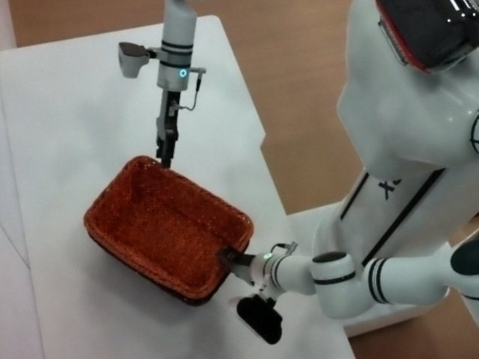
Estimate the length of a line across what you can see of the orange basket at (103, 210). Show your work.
Physical size ≈ 21.3 cm
Edge pixels: (139, 270), (195, 182)
Apparent size = √((195 - 139)² + (270 - 182)²) = 104 px
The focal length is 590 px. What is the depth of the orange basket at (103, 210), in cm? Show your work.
Distance from the camera = focal length · physical size / apparent size = 590 · 21.3 / 104 = 120.8 cm
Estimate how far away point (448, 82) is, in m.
0.898
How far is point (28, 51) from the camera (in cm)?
151.0
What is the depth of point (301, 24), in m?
2.609
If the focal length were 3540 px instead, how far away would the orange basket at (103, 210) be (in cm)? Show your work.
Distance from the camera = focal length · physical size / apparent size = 3540 · 21.3 / 104 = 725.0 cm
